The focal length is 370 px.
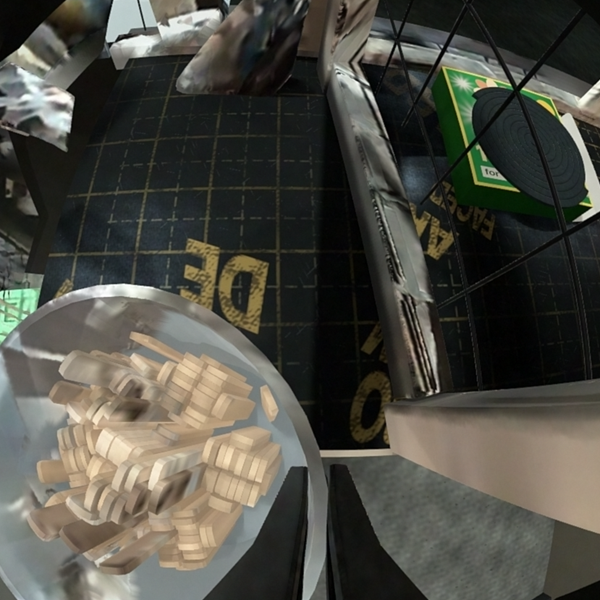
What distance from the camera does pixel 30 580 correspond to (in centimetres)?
8.1

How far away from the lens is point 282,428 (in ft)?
0.67

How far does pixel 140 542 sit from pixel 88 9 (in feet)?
1.15

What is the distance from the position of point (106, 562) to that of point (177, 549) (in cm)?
4.5

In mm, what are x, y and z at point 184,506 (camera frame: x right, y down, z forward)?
(-50, 88, 135)

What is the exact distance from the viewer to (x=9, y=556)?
0.268 feet

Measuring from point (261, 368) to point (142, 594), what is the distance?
125 millimetres

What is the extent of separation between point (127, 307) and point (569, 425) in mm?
135

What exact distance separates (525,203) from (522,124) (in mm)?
74

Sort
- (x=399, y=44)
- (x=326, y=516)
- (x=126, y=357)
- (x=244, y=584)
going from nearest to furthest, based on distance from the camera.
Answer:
(x=244, y=584) < (x=326, y=516) < (x=126, y=357) < (x=399, y=44)

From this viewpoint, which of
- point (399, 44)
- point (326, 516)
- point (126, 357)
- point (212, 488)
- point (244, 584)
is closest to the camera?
point (244, 584)

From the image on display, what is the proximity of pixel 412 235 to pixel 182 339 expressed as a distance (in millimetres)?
143

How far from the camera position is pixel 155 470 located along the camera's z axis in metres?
0.09

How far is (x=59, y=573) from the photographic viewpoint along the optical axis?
3.80 inches

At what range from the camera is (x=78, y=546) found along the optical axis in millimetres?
86

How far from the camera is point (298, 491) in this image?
8.0 centimetres

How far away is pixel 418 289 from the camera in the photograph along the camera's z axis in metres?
0.20

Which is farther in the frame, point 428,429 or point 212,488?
point 428,429

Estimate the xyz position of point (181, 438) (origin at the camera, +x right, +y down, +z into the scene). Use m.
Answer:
(-0.052, 0.060, 0.147)

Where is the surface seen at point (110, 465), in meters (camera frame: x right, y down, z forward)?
(-0.069, 0.060, 0.112)

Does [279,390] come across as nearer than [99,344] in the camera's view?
Yes

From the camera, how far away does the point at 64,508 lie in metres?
0.10
